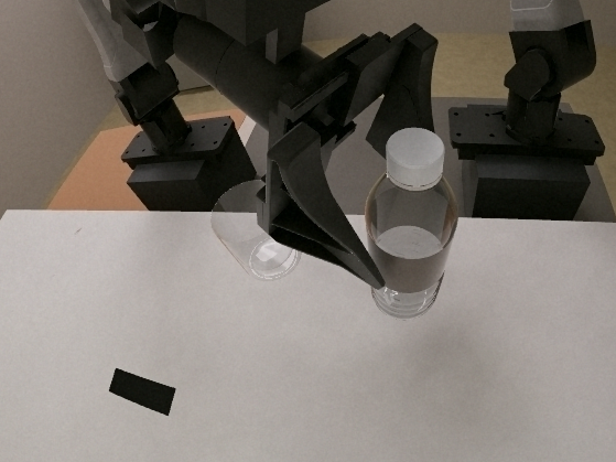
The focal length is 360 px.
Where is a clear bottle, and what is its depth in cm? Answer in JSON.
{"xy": [412, 242], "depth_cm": 19.2}
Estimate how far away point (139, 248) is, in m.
0.423
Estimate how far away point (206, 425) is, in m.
0.275
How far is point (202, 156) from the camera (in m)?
0.493
